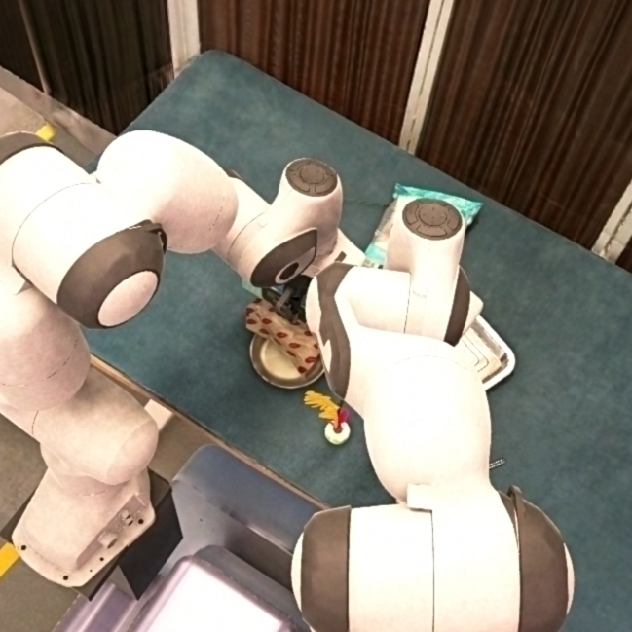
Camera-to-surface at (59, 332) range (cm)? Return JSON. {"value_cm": 92}
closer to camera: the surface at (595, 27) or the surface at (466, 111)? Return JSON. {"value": "surface at (595, 27)"}
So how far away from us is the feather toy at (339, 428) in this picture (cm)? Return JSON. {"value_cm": 150}
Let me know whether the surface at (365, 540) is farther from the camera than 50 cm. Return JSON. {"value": true}
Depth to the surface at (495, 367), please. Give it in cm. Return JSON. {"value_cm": 159}
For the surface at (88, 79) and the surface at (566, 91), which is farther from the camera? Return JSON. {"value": "surface at (88, 79)"}
